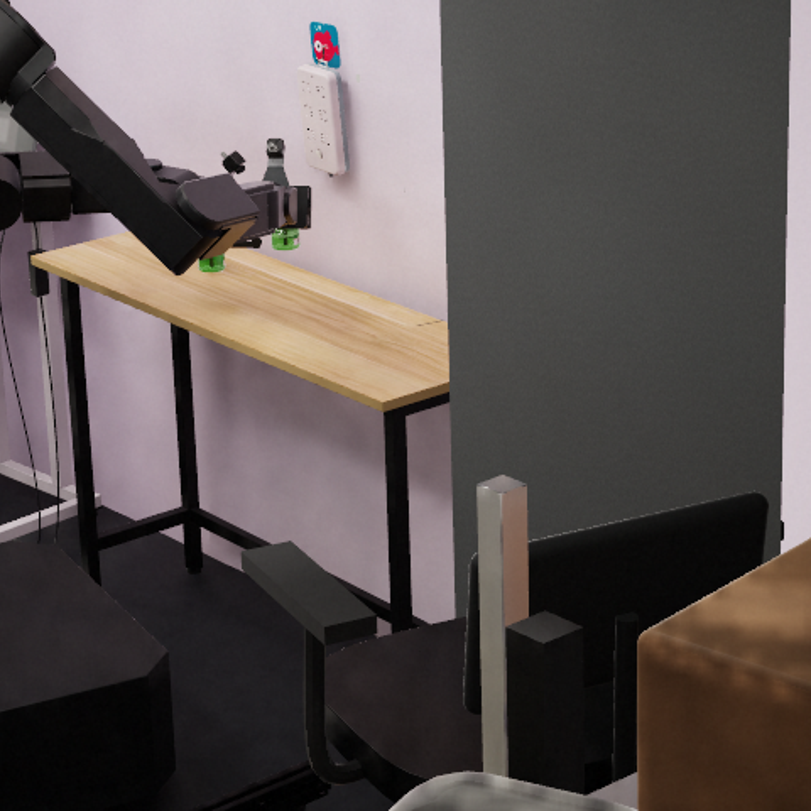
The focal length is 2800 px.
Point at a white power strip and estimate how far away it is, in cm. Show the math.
Position in the image: (318, 120)
Endpoints: (317, 63), (329, 177)
Apparent span = √((329 - 317)² + (177 - 63)²) = 115 px
Actual span ≈ 19.3 cm
Depth = focal length × actual span / apparent span = 2800 × 19.3 / 115 = 469.9 cm
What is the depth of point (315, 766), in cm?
354.9
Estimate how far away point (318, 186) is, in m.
4.71
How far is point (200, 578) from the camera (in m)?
5.22
